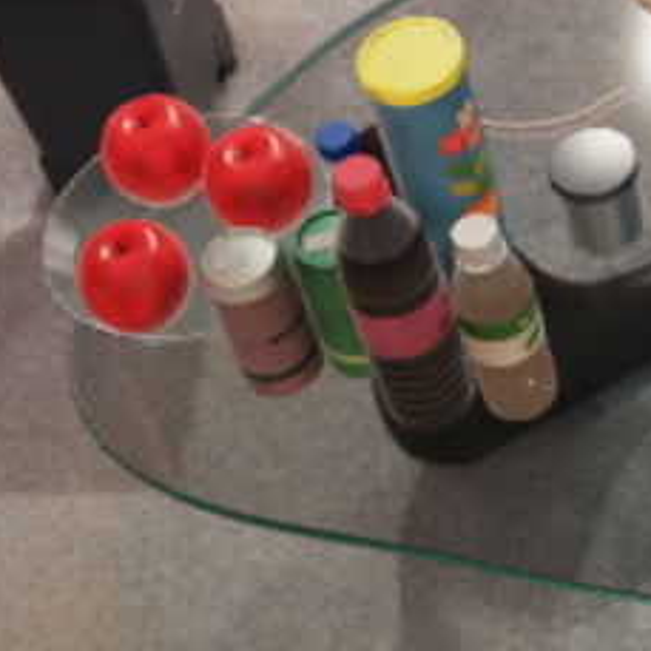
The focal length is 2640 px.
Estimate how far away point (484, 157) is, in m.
1.721
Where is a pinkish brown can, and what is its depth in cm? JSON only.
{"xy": [245, 291], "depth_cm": 166.8}
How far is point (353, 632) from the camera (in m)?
2.092
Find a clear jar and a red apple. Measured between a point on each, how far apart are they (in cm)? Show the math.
Clear jar: at (595, 160), depth ≈ 175.6 cm
Red apple: at (265, 191), depth ≈ 178.9 cm
Gap across the image ≈ 22.5 cm
Depth gap = 178.9 - 175.6 = 3.3 cm
Straight-line distance = √(gap across the image² + depth gap²) = √(22.5² + 3.3²) = 22.7 cm
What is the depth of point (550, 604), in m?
2.081
